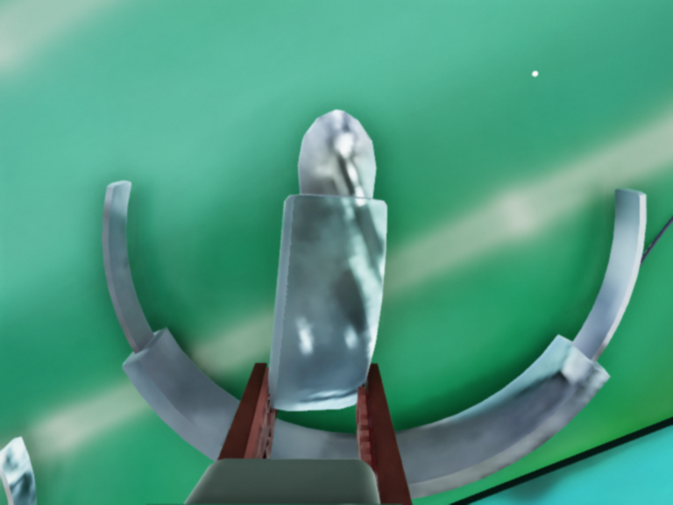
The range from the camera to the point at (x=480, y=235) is 15.4 centimetres.
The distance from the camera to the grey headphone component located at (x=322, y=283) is 11.5 centimetres.
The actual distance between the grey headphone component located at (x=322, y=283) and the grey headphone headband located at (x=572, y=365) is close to 9.5 centimetres.
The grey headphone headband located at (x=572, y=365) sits 14.9 centimetres from the camera.
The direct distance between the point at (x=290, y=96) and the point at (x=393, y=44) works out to 3.5 centimetres.
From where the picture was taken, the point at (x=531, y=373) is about 16.4 centimetres away.
